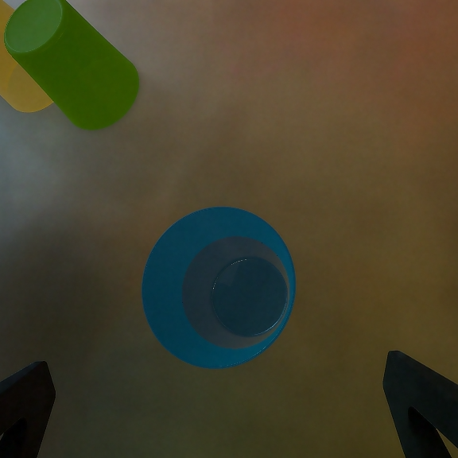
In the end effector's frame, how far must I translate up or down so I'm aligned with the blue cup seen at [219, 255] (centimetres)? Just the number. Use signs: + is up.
-2
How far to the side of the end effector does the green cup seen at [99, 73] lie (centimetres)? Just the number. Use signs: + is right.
-10
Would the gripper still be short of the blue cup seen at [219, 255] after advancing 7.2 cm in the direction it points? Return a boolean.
True
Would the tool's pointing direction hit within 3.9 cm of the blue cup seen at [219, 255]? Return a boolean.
True
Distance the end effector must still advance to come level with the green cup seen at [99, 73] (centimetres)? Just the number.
23
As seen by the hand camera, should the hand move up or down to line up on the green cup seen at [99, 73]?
up
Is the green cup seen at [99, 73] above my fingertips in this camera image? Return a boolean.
True
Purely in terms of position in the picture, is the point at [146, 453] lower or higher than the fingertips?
Lower
